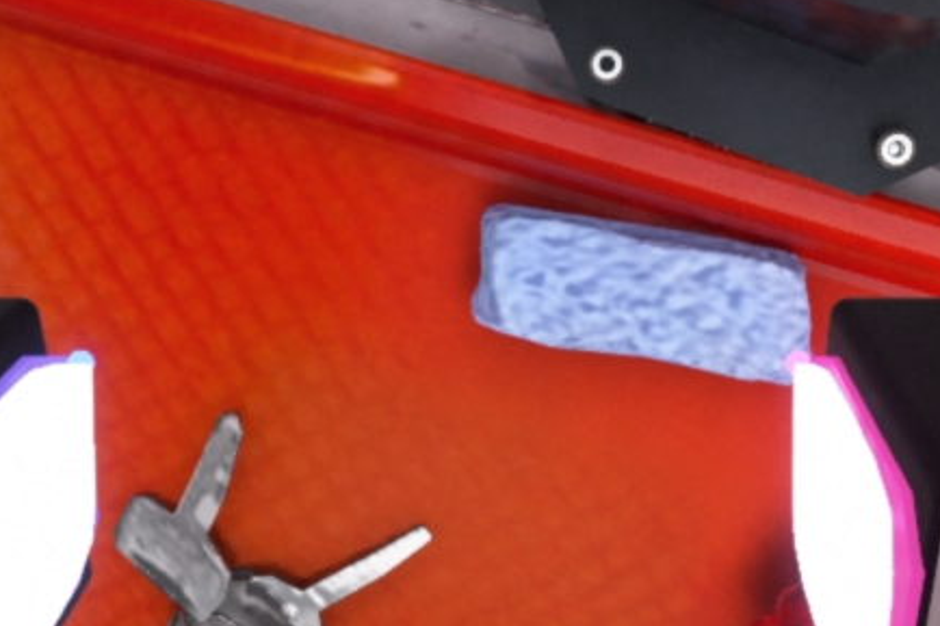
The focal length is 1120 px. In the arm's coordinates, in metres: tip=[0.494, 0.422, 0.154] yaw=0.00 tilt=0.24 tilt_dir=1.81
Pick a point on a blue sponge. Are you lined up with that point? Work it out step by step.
Blue sponge: at (559, 267)
Where the gripper would land: (546, 243)
Error right in the image ~ 0.003 m
Error up in the image ~ -0.005 m
Image right, in the arm's axes = (cos(yaw), sin(yaw)) = (cos(0.00), sin(0.00)) = (1.000, 0.000)
Image up, in the arm's axes = (-sin(yaw), cos(yaw)) = (0.000, 1.000)
Move = error right * image right + error up * image up = 0.003 * (1.000, 0.000) + (-0.005) * (0.000, 1.000) = (0.003, -0.005) m
Target = tip + move = (0.494, 0.422) + (0.003, -0.005) = (0.497, 0.417) m
Distance to move = sqrt(0.003**2 + (-0.005)**2) = 0.006 m
Lined up (within 0.02 m)? 0.006 < 0.02, so yes
